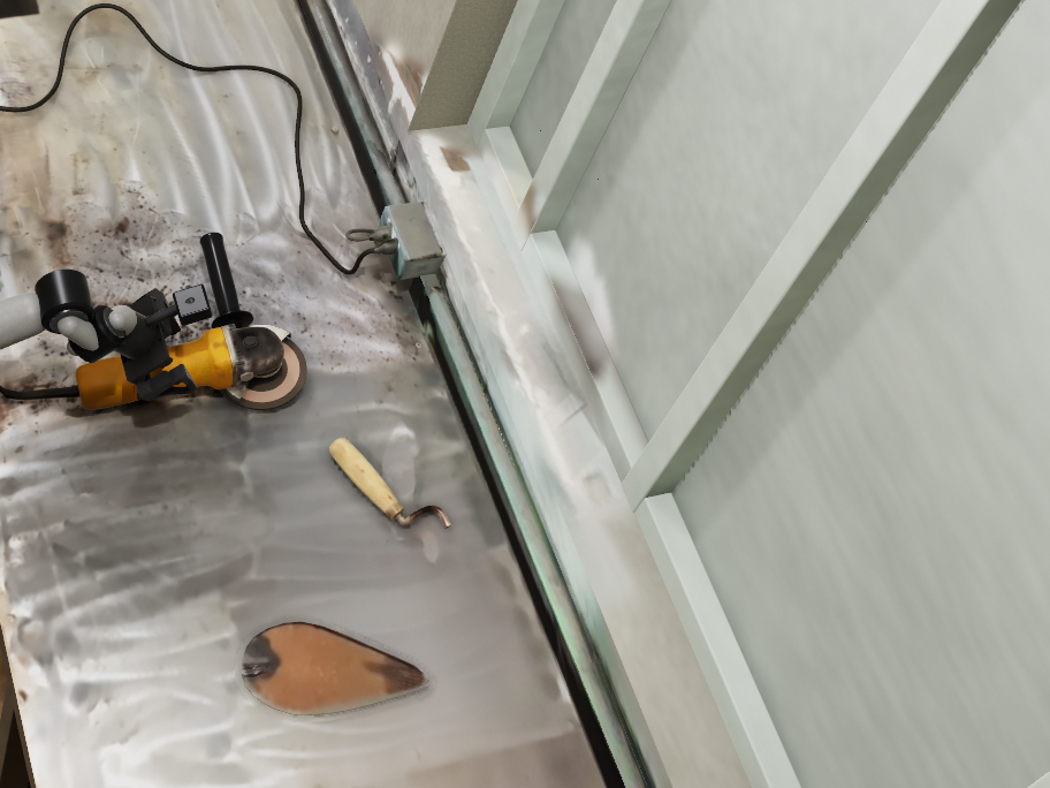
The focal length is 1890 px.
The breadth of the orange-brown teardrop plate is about 11 centimeters.
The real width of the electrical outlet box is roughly 9 centimeters.
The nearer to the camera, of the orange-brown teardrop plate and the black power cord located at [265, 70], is the orange-brown teardrop plate.
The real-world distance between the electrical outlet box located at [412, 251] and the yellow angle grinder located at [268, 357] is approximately 28 centimeters.
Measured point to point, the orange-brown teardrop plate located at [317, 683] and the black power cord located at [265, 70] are 100 centimeters apart.
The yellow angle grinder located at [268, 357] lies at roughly 253 centimeters from the camera.
